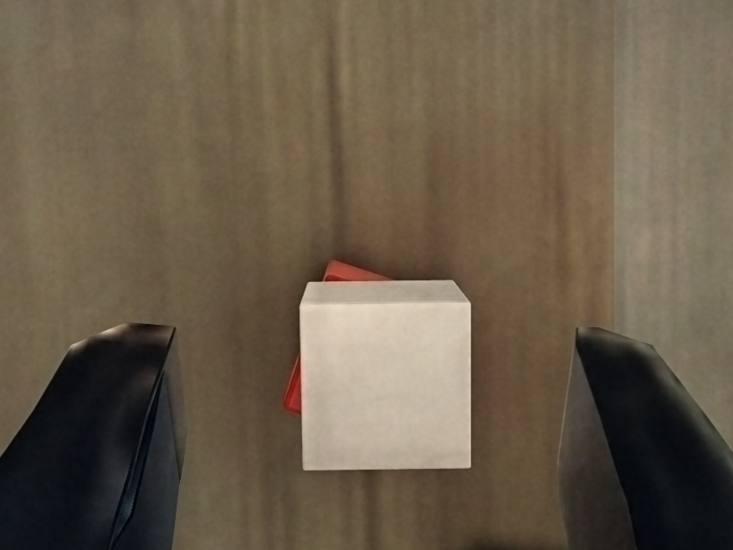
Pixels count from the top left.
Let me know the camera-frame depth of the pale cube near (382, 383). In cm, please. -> It's about 16.2 centimetres away.
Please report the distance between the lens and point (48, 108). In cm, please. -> Approximately 21.2 centimetres.
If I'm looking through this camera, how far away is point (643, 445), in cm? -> Roughly 10.7 centimetres from the viewpoint.
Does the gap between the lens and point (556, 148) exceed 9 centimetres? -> Yes
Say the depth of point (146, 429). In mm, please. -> Close to 111 millimetres.
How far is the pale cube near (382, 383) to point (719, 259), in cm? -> It's about 9.7 centimetres.
